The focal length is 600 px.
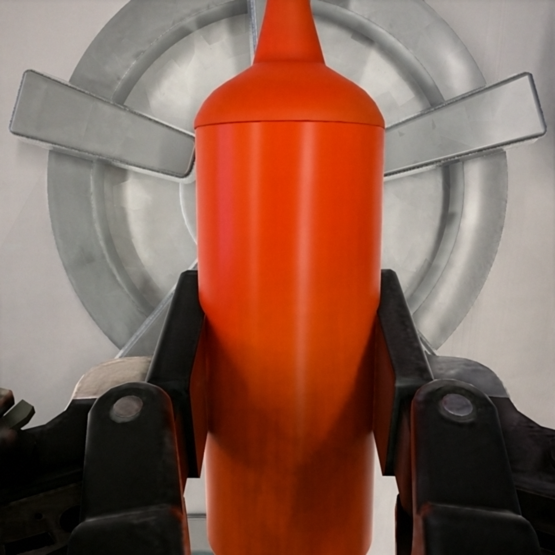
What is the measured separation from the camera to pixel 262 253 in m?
0.097

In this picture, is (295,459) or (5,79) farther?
(5,79)

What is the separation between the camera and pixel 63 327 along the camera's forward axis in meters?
0.184

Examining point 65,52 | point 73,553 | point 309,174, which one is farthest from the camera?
point 65,52

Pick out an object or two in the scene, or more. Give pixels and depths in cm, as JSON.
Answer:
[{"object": "orange-red sauce bottle", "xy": [315, 326], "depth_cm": 10.0}]

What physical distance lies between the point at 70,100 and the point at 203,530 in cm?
13.2

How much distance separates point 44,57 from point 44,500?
0.140 metres

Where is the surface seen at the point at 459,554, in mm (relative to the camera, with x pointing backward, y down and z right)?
(-60, 28, 18)

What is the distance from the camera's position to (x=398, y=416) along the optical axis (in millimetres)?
96

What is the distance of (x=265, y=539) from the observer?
108 millimetres

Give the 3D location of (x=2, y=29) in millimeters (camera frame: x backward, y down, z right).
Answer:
(-175, -73, -80)

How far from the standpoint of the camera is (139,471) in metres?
0.074

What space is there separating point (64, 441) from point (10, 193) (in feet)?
0.385

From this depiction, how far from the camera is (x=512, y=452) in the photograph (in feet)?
0.276

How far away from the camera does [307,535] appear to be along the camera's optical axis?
108 millimetres

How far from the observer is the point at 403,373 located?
0.094 meters

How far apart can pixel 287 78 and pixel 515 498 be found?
6.9 cm
